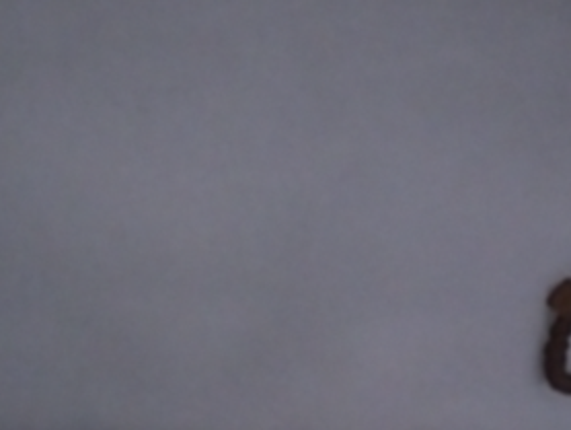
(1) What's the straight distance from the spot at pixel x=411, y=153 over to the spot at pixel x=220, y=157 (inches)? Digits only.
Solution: 2.4
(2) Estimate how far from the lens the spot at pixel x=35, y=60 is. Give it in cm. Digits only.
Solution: 13.5
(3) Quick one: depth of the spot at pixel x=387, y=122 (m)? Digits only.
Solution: 0.142
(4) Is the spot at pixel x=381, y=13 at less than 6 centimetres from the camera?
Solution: No.
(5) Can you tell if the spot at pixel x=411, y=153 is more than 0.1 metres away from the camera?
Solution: Yes.
